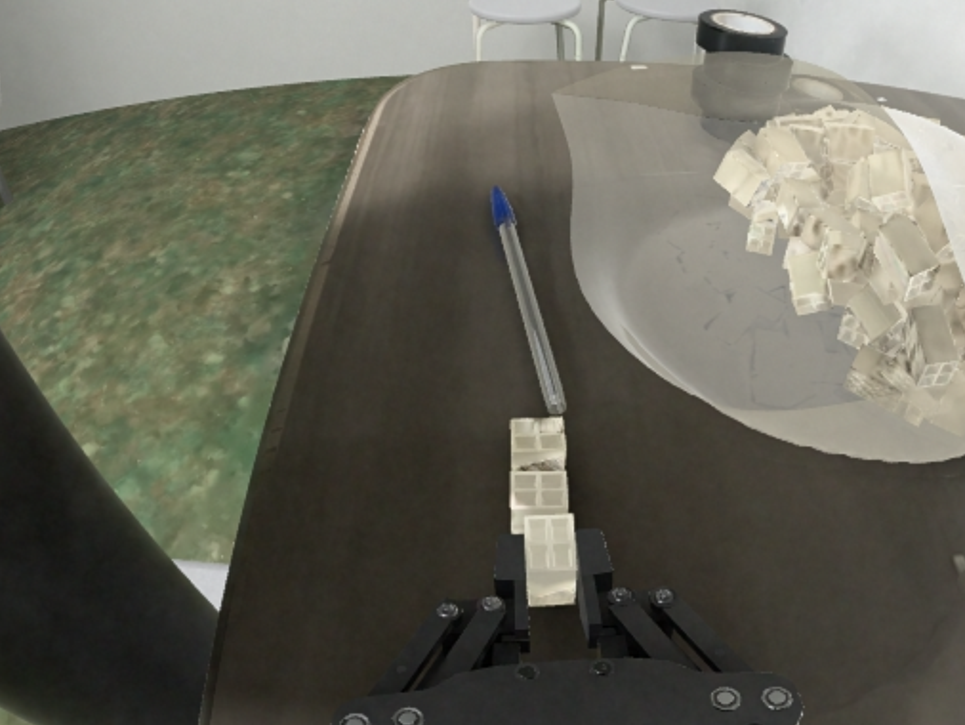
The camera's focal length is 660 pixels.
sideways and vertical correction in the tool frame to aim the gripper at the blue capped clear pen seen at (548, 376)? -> Right by 0.4 centimeters and up by 1.6 centimeters
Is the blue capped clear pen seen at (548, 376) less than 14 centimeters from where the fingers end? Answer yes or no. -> Yes
